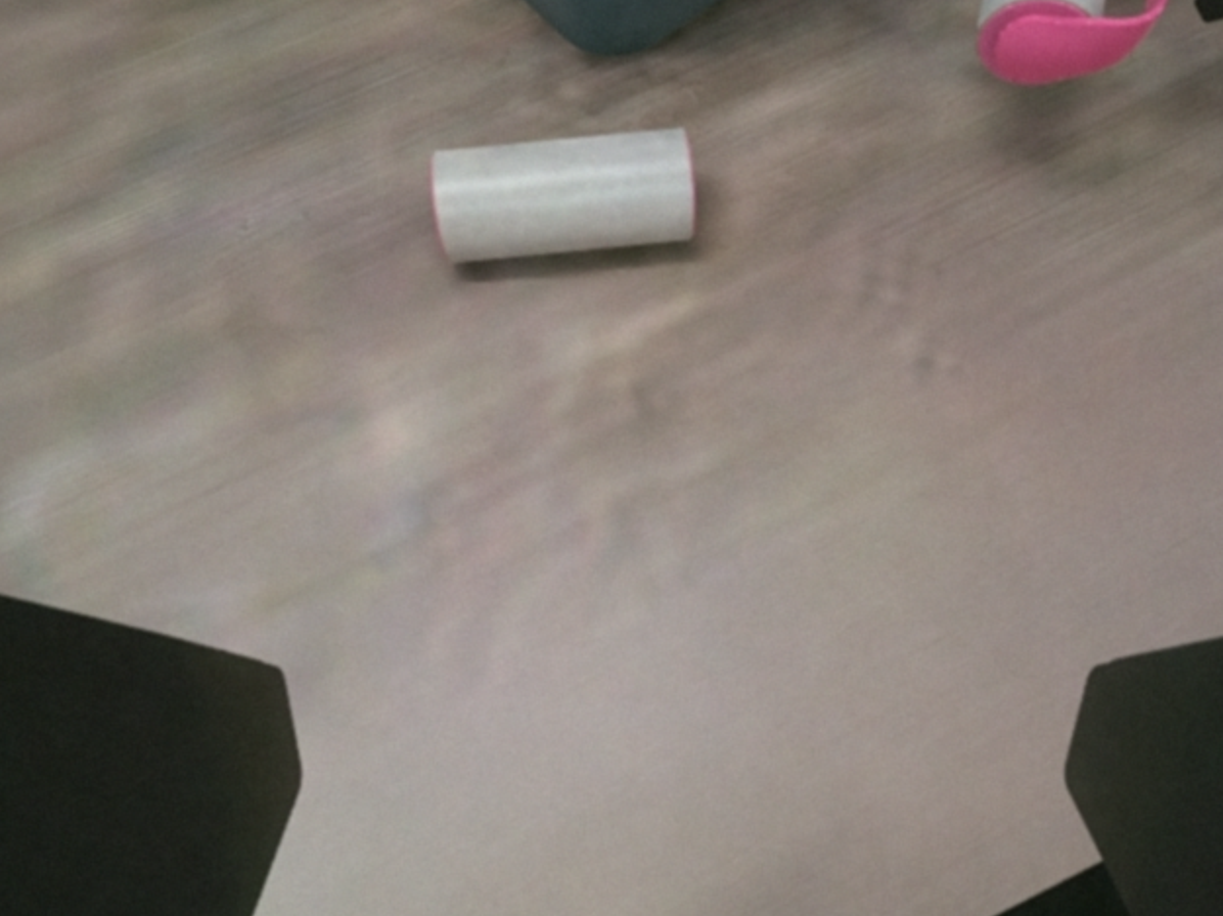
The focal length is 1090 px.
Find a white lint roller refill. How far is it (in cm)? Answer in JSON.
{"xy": [484, 204], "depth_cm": 41.3}
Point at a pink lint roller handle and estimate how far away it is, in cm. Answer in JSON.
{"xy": [1073, 44], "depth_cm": 38.7}
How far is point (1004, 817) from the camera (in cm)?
37.1
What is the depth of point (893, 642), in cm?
39.2
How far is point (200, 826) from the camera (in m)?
0.067
